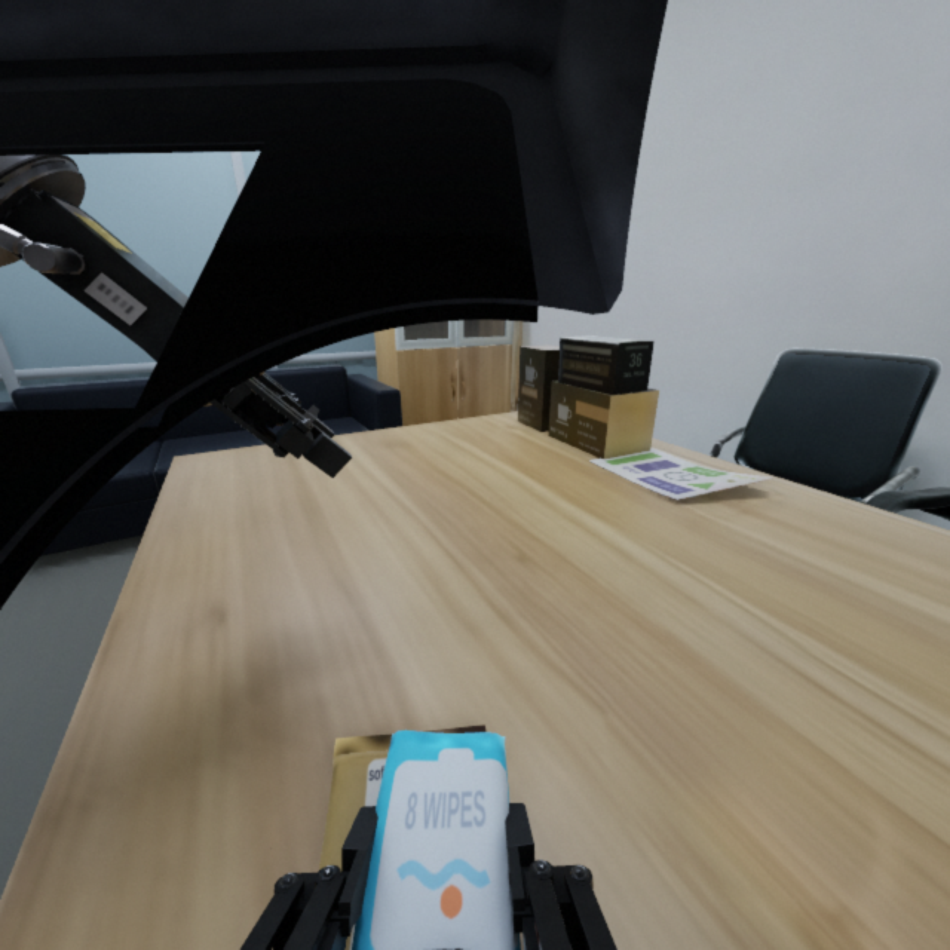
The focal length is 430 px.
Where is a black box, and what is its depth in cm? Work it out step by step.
Pixel: (621, 361)
Opposite edges: (559, 361), (650, 369)
Apparent span = √((650 - 559)² + (369 - 361)²) = 91 px
True span ≈ 14.3 cm
Depth = focal length × true span / apparent span = 430 × 14.3 / 91 = 67.6 cm
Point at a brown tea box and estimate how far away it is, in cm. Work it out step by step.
Pixel: (588, 431)
Opposite edges: (549, 416), (654, 425)
Apparent span = √((654 - 549)² + (425 - 416)²) = 105 px
True span ≈ 17.5 cm
Depth = focal length × true span / apparent span = 430 × 17.5 / 105 = 71.7 cm
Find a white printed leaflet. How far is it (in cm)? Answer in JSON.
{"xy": [685, 478], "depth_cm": 58.1}
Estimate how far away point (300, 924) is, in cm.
10.3
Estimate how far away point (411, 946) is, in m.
0.11
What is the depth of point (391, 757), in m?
0.16
